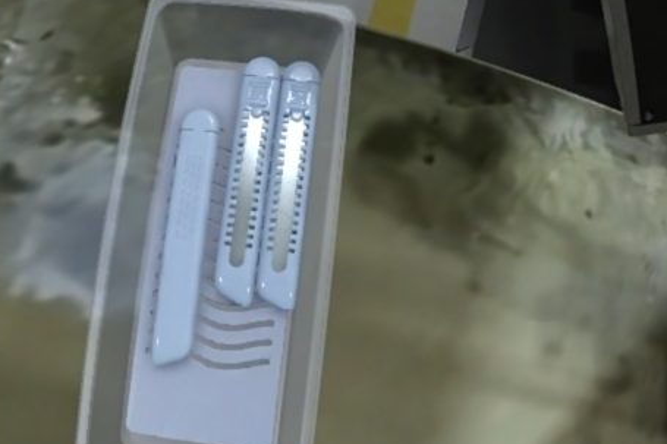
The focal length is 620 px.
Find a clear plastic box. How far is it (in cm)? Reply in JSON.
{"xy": [205, 30], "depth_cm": 36.2}
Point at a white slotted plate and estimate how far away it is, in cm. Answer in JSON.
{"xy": [164, 393], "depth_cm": 35.1}
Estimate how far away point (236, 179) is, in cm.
37.0
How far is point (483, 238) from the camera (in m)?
0.379
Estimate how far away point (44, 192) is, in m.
0.379
